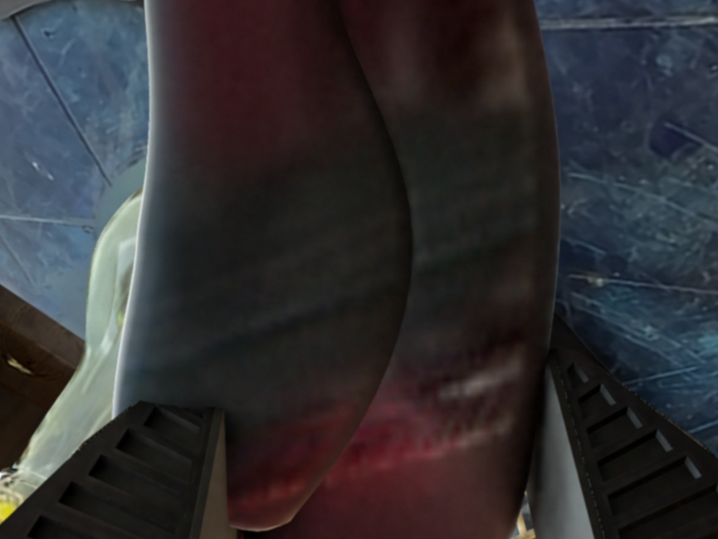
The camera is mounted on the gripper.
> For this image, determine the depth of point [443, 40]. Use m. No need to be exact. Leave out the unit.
0.11
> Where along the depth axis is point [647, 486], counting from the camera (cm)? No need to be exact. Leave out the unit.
11
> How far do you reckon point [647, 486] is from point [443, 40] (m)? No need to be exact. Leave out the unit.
0.06
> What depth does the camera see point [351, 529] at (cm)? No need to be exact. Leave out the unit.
12
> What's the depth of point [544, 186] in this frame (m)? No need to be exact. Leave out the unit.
0.11
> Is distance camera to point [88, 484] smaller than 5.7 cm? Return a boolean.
False
